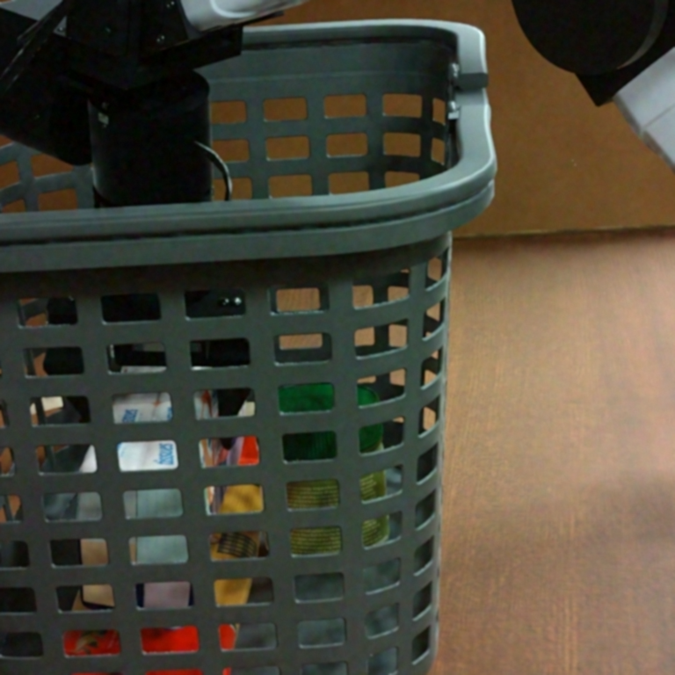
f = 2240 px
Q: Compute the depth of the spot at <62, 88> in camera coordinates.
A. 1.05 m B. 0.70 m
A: A
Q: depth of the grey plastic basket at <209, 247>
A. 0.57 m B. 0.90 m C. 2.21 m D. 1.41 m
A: B
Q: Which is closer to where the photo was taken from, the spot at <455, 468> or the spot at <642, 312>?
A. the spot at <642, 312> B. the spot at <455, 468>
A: B
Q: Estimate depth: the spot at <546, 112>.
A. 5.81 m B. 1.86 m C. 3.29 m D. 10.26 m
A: B
